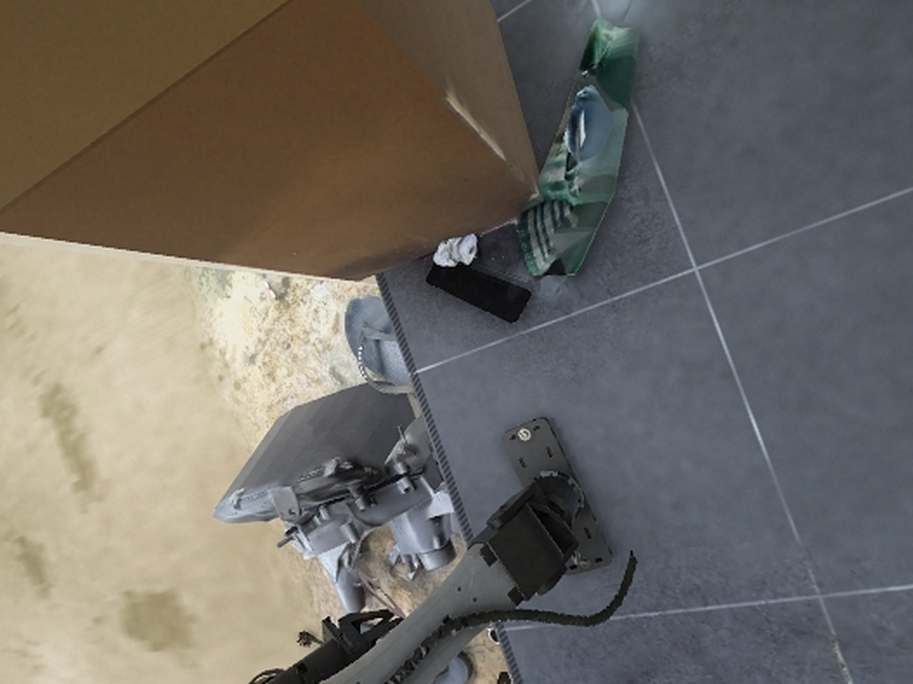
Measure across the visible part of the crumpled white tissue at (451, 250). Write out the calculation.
Actual span: about 5.5 cm
Endpoints: (435, 253), (476, 248)
Span in pixels = sqrt((476 - 435)^2 + (253 - 248)^2) = 41 px
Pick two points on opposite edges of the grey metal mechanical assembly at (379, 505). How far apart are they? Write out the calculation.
Actual span: about 40.6 cm
Endpoints: (270, 426), (453, 560)
Span in pixels = sqrt((453 - 270)^2 + (560 - 426)^2) = 227 px
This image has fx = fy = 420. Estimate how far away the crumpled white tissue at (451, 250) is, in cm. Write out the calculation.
Distance = focal length * actual span / span in pixels = 420 * 5.5 / 41 = 56.3 cm
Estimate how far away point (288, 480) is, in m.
0.562
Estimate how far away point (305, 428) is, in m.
0.706
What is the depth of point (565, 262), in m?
0.500
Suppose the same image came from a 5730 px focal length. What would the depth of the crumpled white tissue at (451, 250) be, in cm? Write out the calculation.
Distance = focal length * actual span / span in pixels = 5730 * 5.5 / 41 = 768.7 cm
